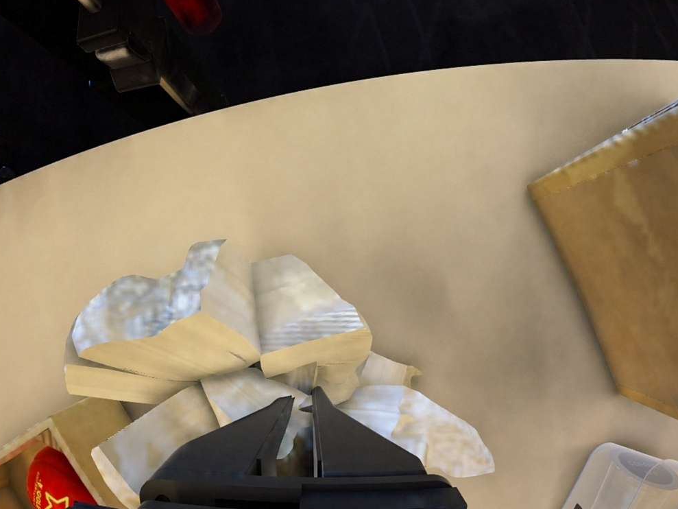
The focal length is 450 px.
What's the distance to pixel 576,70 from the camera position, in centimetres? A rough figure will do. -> 24
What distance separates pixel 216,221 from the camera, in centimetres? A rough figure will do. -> 23
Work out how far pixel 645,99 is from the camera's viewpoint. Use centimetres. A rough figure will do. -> 24
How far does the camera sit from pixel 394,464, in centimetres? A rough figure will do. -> 8
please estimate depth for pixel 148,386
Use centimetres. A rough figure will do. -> 14
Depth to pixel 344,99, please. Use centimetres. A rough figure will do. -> 24
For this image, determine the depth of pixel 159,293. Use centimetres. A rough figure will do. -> 14
